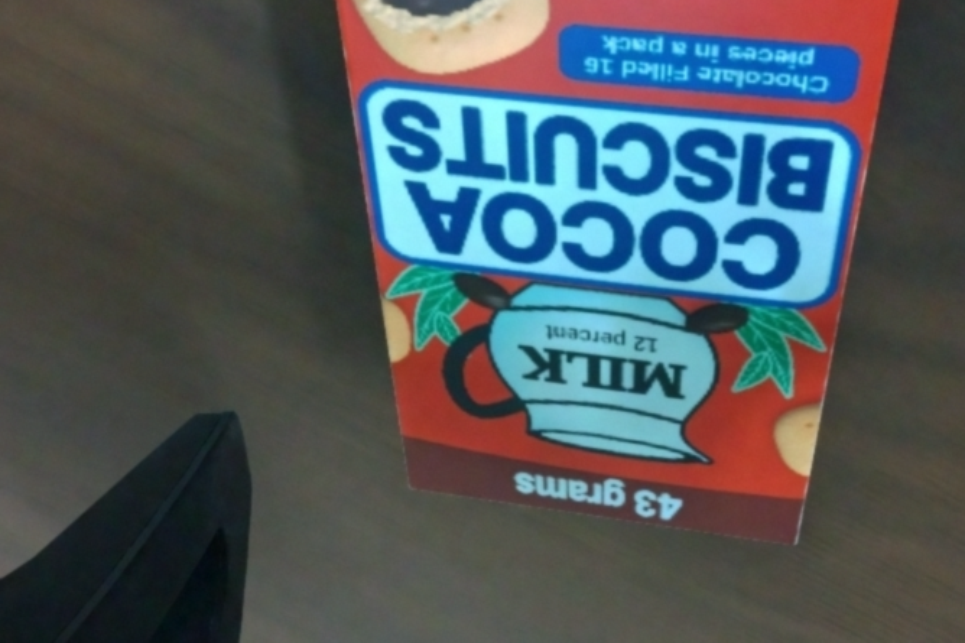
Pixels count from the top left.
**Question:** What's the depth to point [556, 98]?
**Answer:** 14.9 centimeters

**Question:** Measure the gap from the fingertips to point [29, 22].
**Answer:** 13.3 centimeters

**Question:** teleop check: sideways distance from claw to point [556, 98]?
**Answer:** 0.9 centimeters left

